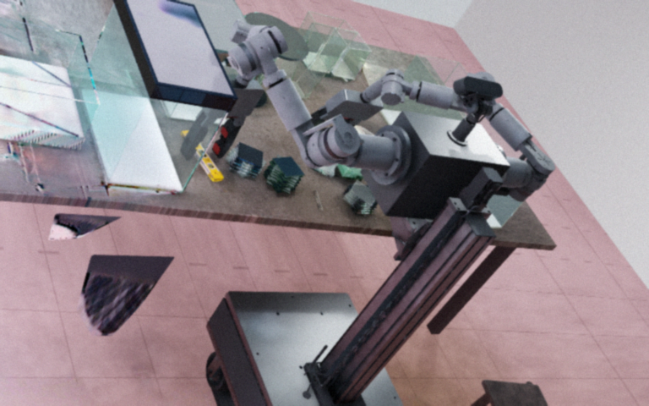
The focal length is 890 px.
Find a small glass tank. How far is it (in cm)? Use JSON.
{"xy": [361, 51], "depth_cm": 371.0}
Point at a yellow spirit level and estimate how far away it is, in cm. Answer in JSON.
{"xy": [205, 162], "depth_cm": 285.3}
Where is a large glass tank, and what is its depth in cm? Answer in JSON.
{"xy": [139, 126], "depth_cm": 245.1}
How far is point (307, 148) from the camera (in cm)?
234.9
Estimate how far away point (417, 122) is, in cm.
249.0
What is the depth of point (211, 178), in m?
2.826
